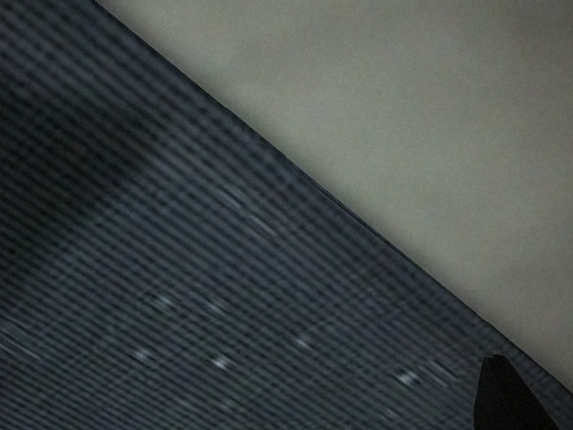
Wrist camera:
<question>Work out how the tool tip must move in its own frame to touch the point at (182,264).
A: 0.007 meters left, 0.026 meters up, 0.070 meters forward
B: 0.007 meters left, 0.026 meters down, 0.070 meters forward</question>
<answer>B</answer>
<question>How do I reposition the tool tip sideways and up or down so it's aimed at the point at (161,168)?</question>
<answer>0.011 meters left, 0.001 meters up</answer>
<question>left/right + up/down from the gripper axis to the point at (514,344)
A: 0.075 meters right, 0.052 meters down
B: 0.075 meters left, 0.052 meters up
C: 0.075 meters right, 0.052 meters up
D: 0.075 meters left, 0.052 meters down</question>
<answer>A</answer>
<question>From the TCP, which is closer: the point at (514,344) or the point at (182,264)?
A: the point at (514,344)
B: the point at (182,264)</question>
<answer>B</answer>
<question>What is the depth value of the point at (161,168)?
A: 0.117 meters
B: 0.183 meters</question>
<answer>B</answer>
